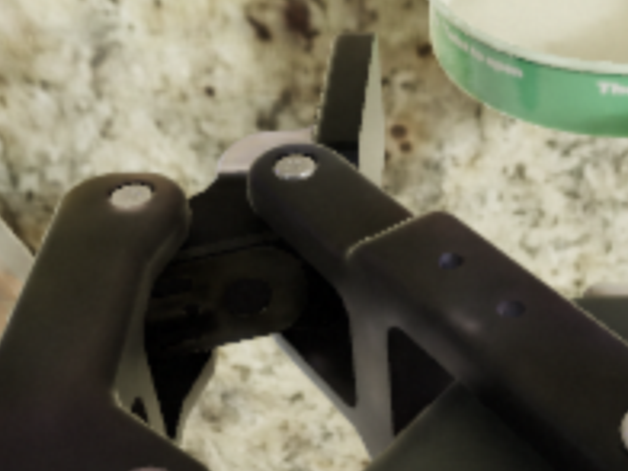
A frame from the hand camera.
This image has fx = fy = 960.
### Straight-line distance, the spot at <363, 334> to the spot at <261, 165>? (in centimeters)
It's about 2.6 cm.

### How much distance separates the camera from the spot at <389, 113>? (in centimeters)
That's 24.7 cm.

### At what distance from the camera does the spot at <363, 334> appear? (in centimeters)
10.1 cm, roughly.

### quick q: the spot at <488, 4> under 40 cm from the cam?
yes

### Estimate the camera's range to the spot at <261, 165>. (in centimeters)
The depth is 11.5 cm.

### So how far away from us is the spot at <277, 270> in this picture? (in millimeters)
117 mm, roughly.

